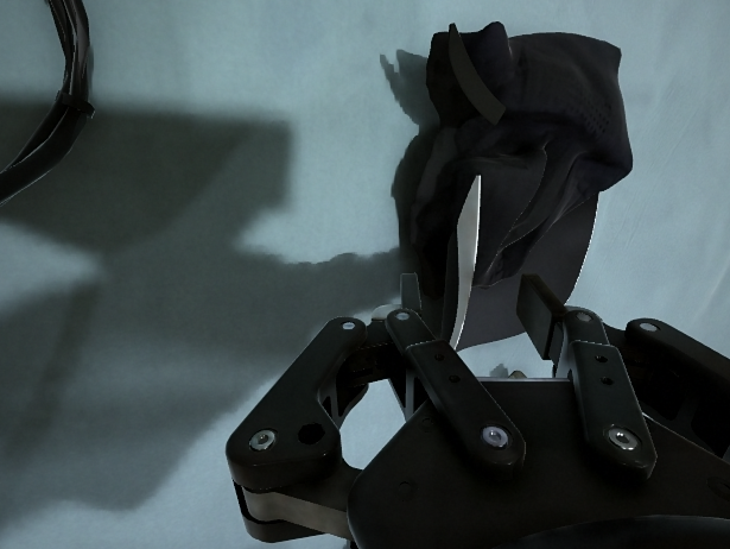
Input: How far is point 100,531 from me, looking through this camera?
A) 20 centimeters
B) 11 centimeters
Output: A
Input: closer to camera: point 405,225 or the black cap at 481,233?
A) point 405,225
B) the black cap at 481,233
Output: B
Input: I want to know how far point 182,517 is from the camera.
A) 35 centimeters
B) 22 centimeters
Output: B
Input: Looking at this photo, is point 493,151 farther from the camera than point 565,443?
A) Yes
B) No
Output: A
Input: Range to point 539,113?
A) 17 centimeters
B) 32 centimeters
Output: A
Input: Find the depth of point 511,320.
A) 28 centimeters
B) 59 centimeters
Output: A
